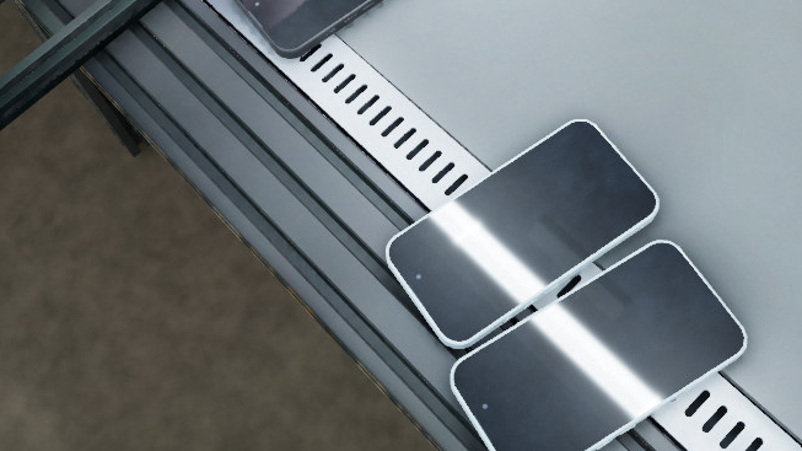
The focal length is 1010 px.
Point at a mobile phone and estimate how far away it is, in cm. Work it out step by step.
Location: (547, 226)
Endpoints: (413, 303), (626, 159)
Size in pixels = √((626 - 413)² + (303 - 159)²) = 257 px
Real size ≈ 15.0 cm
Distance from the camera = focal length · real size / size in pixels = 1010 · 15.0 / 257 = 58.9 cm
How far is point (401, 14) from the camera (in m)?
0.664
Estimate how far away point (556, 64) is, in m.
0.632
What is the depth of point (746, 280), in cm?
55.7
